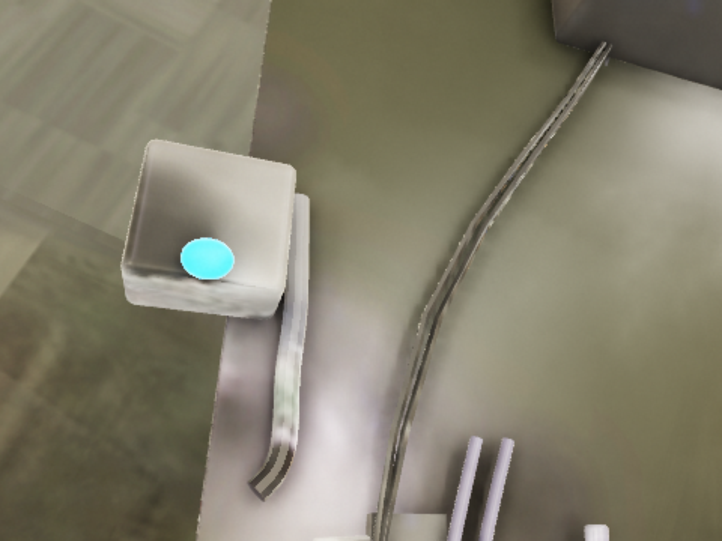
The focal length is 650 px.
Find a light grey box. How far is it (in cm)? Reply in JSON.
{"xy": [215, 242], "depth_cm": 27.8}
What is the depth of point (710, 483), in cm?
39.0
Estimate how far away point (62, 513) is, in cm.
89.6
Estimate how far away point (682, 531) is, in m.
0.37
